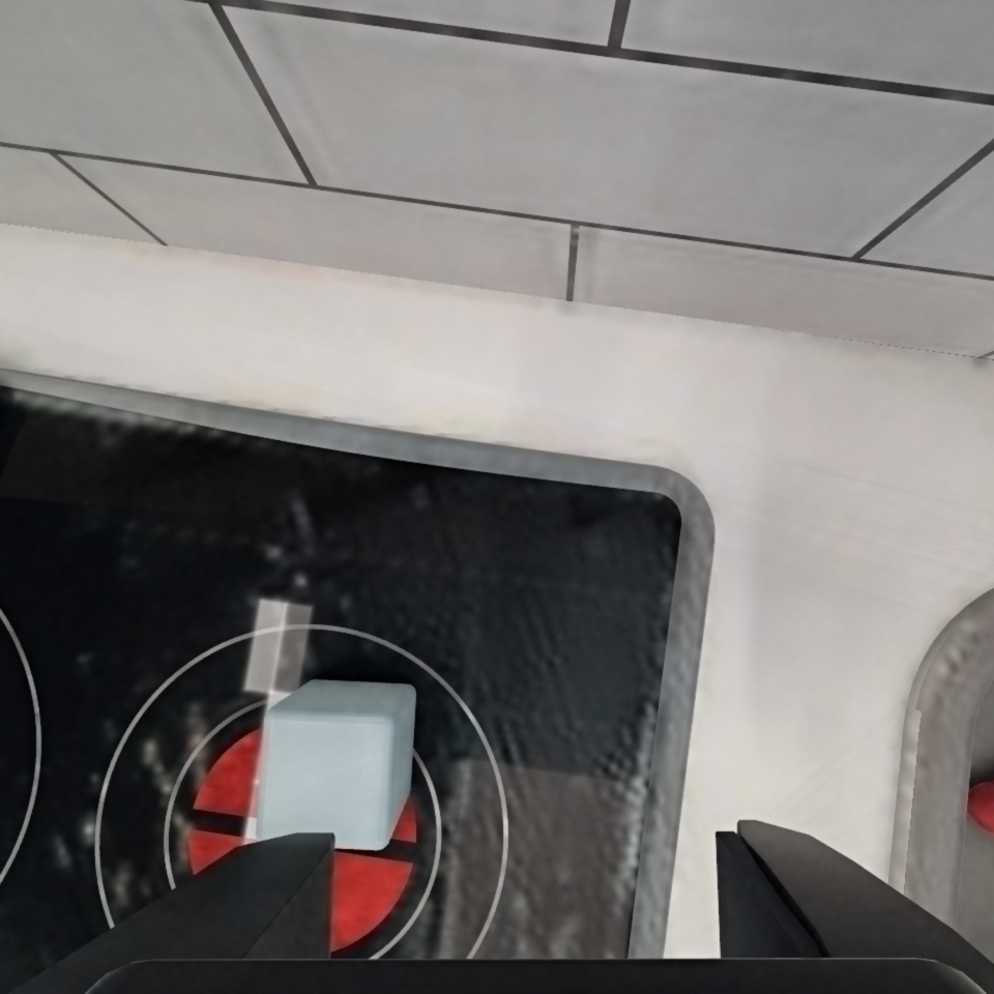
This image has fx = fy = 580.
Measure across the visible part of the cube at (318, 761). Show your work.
Real size ≈ 3.1 cm
Endpoints: (261, 757), (412, 769)
Size in the image = sqrt((412 - 261)^2 + (769 - 757)^2) = 151 px
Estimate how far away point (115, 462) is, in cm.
13.4
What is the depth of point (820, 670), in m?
0.134
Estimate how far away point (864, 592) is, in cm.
13.5
